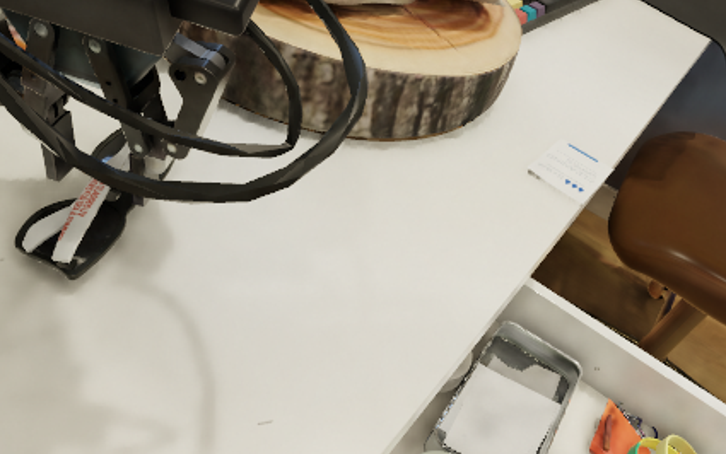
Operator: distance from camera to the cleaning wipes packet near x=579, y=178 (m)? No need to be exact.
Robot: 0.50m
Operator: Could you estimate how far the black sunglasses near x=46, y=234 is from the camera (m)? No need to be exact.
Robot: 0.32m
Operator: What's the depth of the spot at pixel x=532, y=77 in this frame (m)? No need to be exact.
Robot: 0.62m
